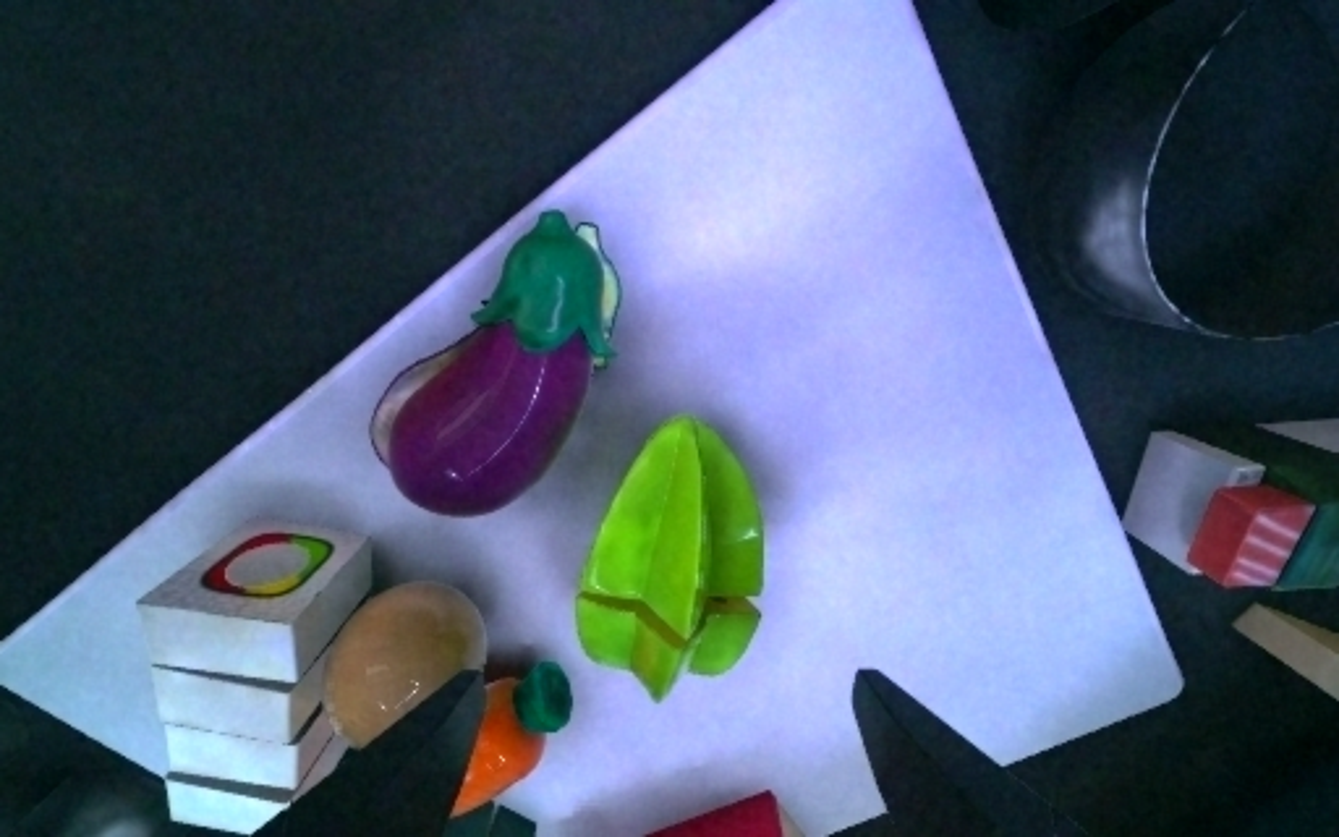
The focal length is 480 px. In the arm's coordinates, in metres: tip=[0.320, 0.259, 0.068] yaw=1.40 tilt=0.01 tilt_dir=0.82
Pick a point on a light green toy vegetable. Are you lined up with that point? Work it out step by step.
Light green toy vegetable: at (628, 639)
Going straight down, the gripper lands at: (668, 599)
Error right in the picture ≈ -0.010 m
Error up in the picture ≈ -0.011 m
Picture right, in the arm's axes = (cos(yaw), sin(yaw)) = (cos(1.40), sin(1.40)) = (0.170, 0.985)
Picture up, in the arm's axes = (-sin(yaw), cos(yaw)) = (-0.985, 0.170)
Move = error right × picture right + error up × picture up = -0.010 × (0.170, 0.985) + (-0.011) × (-0.985, 0.170) = (0.009, -0.012) m
Goal = tip + move = (0.320, 0.259) + (0.009, -0.012) = (0.329, 0.247) m
Distance to move = √(0.009² + (-0.012)²) = 0.015 m
Lined up (within 0.02 m)? 0.015 < 0.02, so yes
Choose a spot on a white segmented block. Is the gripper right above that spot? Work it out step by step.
White segmented block: at (231, 626)
Going straight down, the gripper lands at: (668, 599)
Error right in the picture ≈ -0.108 m
Error up in the picture ≈ -0.002 m
Picture right, in the arm's axes = (cos(yaw), sin(yaw)) = (cos(1.40), sin(1.40)) = (0.170, 0.985)
Picture up, in the arm's axes = (-sin(yaw), cos(yaw)) = (-0.985, 0.170)
Move = error right × picture right + error up × picture up = -0.108 × (0.170, 0.985) + (-0.002) × (-0.985, 0.170) = (-0.016, -0.107) m
Goal = tip + move = (0.320, 0.259) + (-0.016, -0.107) = (0.304, 0.152) m
Distance to move = √((-0.016)² + (-0.107)²) = 0.108 m
Lined up (within 0.02 m)? 0.108 ≥ 0.02, so no
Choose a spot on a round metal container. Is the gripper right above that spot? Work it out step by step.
Round metal container: at (1157, 61)
Going straight down, the gripper lands at: (668, 599)
Error right in the picture ≈ 0.098 m
Error up in the picture ≈ 0.119 m
Picture right, in the arm's axes = (cos(yaw), sin(yaw)) = (cos(1.40), sin(1.40)) = (0.170, 0.985)
Picture up, in the arm's axes = (-sin(yaw), cos(yaw)) = (-0.985, 0.170)
Move = error right × picture right + error up × picture up = 0.098 × (0.170, 0.985) + 0.119 × (-0.985, 0.170) = (-0.101, 0.117) m
Goal = tip + move = (0.320, 0.259) + (-0.101, 0.117) = (0.219, 0.376) m
Distance to move = √((-0.101)² + 0.117²) = 0.155 m
Lined up (within 0.02 m)? 0.155 ≥ 0.02, so no
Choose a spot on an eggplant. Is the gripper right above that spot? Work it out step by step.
Eggplant: at (511, 398)
Going straight down, the gripper lands at: (668, 599)
Error right in the picture ≈ -0.034 m
Error up in the picture ≈ 0.054 m
Picture right, in the arm's axes = (cos(yaw), sin(yaw)) = (cos(1.40), sin(1.40)) = (0.170, 0.985)
Picture up, in the arm's axes = (-sin(yaw), cos(yaw)) = (-0.985, 0.170)
Move = error right × picture right + error up × picture up = -0.034 × (0.170, 0.985) + 0.054 × (-0.985, 0.170) = (-0.059, -0.024) m
Goal = tip + move = (0.320, 0.259) + (-0.059, -0.024) = (0.261, 0.235) m
Distance to move = √((-0.059)² + (-0.024)²) = 0.064 m
Lined up (within 0.02 m)? 0.064 ≥ 0.02, so no
